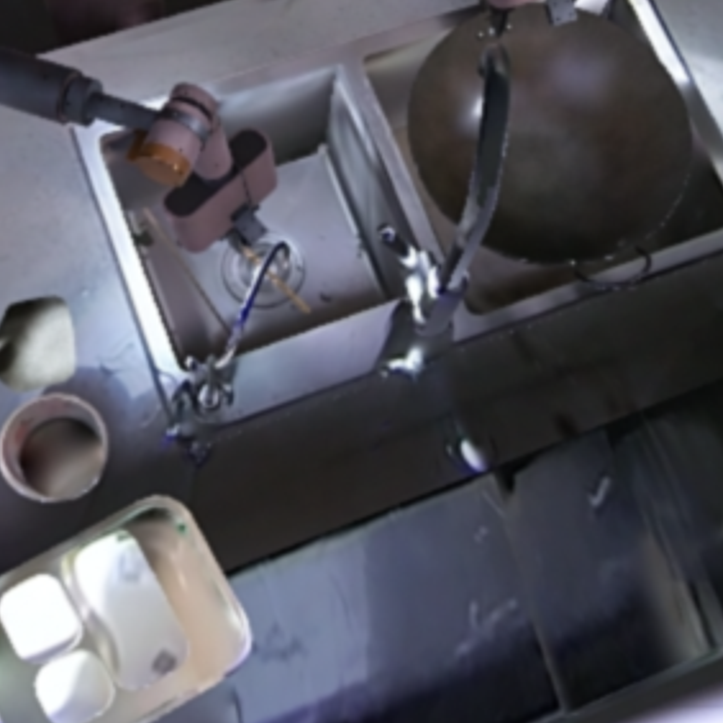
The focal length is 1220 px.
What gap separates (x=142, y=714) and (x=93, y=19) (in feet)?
3.365

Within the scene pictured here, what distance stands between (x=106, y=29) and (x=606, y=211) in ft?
2.544

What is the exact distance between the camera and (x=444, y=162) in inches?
60.56

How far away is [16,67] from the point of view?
1.243 meters

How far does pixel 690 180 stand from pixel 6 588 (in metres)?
0.967

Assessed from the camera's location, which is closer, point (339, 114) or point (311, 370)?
point (311, 370)

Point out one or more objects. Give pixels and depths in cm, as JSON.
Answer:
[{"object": "metal spatula", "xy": [32, 332], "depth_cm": 133.3}, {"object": "kitchen tap spout", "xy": [485, 173], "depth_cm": 107.9}, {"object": "white elongated block", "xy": [132, 624], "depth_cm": 113.0}, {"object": "white rounded block", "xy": [44, 601], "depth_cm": 112.8}]

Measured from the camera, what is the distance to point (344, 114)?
1534 millimetres

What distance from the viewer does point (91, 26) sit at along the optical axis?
1.754 meters

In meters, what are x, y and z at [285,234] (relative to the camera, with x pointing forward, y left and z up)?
(1.642, 0.102, 0.172)

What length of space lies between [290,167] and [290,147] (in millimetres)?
32

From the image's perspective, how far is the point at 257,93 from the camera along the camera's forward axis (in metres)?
1.476

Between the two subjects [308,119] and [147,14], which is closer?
[308,119]

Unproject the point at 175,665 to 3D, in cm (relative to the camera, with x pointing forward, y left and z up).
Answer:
(112.3, 16.9, -27.6)

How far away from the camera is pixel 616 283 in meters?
1.413

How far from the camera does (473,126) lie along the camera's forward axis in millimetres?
1572

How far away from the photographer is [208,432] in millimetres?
1351

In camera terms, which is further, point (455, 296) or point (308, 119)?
point (308, 119)
